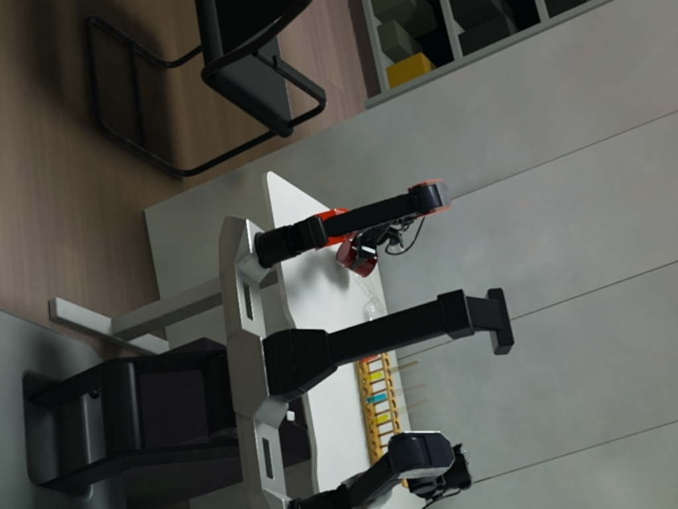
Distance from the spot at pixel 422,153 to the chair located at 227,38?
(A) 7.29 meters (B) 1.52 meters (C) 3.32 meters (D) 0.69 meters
(D) 0.69 meters
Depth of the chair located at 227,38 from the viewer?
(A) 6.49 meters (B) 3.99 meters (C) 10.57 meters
(B) 3.99 meters
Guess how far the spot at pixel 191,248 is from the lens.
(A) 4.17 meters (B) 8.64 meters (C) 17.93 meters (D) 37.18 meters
(A) 4.17 meters
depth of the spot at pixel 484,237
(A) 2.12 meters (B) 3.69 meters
(B) 3.69 meters
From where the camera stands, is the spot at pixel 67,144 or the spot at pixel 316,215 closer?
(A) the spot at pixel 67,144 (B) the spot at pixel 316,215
(B) the spot at pixel 316,215
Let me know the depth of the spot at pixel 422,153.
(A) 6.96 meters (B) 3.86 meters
(B) 3.86 meters
